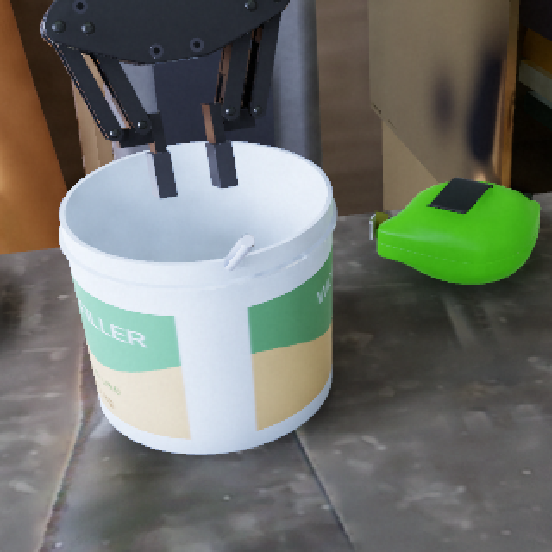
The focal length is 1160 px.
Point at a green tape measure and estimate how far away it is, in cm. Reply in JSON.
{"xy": [463, 242], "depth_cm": 55.0}
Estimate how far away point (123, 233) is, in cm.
51.0
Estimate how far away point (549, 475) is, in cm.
44.6
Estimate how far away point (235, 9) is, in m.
0.426
